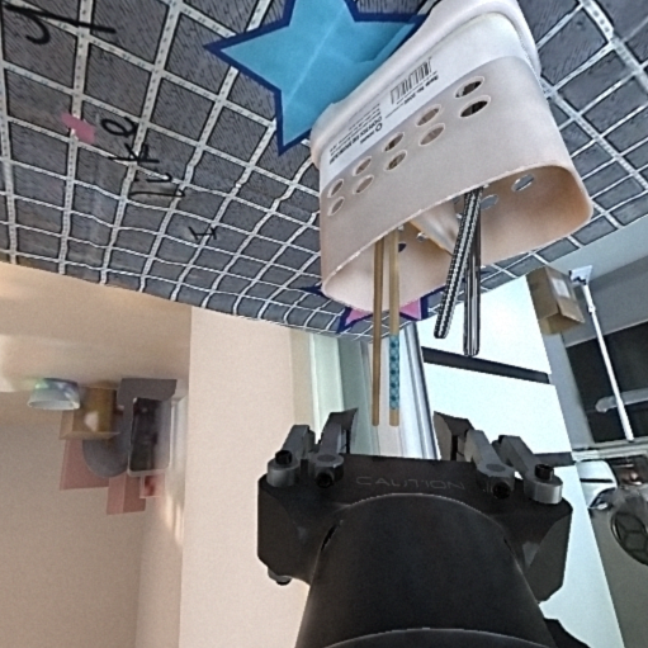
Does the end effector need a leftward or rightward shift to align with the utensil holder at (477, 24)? right
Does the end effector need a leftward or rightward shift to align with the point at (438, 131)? right
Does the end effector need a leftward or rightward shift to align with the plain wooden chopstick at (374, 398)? left
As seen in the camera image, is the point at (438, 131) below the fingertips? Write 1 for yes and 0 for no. 0
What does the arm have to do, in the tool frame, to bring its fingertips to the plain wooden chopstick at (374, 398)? left: 14 mm, then down: 16 mm, then forward: 95 mm
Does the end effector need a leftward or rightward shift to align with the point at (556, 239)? right
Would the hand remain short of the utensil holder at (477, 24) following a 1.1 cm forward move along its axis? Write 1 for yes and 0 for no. 1
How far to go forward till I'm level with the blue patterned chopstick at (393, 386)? ~92 mm
